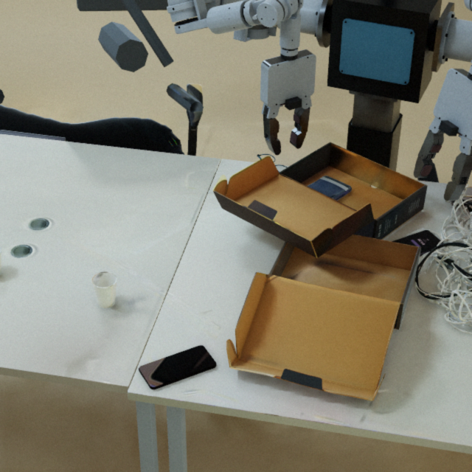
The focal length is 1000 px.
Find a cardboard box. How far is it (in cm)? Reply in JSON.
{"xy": [313, 220], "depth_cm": 260.6}
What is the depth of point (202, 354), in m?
2.297
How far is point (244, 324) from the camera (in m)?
2.304
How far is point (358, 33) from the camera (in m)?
2.900
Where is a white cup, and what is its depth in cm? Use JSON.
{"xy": [104, 283], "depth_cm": 245.5}
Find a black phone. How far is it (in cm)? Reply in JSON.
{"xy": [202, 358], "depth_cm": 228.5}
